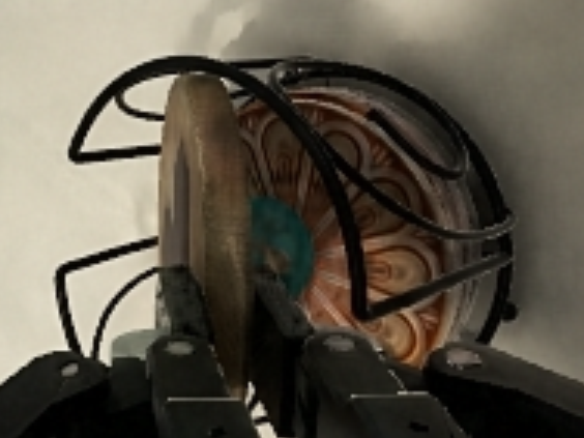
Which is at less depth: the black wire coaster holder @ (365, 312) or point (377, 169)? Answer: black wire coaster holder @ (365, 312)
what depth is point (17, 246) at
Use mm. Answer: 387
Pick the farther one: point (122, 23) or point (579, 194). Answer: point (122, 23)
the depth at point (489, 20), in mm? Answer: 224
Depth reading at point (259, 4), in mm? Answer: 266
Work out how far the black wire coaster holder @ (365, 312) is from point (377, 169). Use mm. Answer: 62
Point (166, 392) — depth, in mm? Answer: 107
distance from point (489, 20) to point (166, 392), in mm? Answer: 159
